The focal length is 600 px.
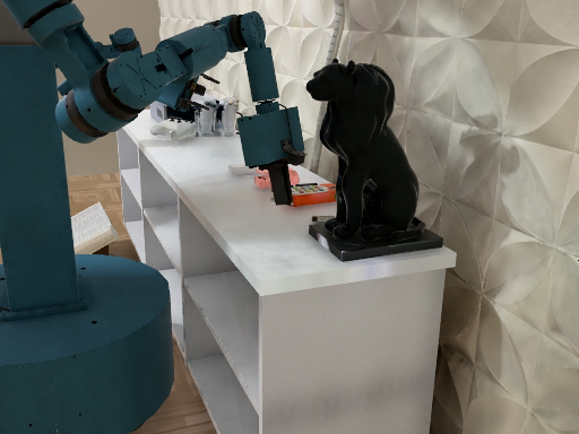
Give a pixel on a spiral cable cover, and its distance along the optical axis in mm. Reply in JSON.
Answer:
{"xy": [340, 12], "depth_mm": 1387}

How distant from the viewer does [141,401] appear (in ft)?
4.241

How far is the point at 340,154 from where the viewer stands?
0.959 m

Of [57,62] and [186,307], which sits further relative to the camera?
[186,307]

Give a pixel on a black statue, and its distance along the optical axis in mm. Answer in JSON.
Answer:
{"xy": [369, 94], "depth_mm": 910}

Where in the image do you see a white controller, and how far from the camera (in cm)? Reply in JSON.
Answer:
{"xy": [167, 126], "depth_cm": 191.0}

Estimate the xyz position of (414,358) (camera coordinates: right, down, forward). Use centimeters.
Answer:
(21.6, 24.5, 104.2)

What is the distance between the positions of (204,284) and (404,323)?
0.582 m

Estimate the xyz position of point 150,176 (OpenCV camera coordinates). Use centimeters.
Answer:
(-45.6, -13.2, 198.3)

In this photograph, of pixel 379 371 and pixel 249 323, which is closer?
pixel 379 371

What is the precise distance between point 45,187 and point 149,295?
341 millimetres

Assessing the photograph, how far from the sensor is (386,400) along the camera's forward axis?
1046mm

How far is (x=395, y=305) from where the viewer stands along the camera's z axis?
991mm

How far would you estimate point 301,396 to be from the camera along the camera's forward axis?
3.192 ft

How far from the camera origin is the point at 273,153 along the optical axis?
1029mm

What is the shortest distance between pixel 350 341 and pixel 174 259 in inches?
28.75

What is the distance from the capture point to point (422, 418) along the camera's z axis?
3.585ft

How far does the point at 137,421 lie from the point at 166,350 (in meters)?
0.162

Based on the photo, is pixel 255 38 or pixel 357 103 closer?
pixel 357 103

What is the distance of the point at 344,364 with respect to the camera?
987mm
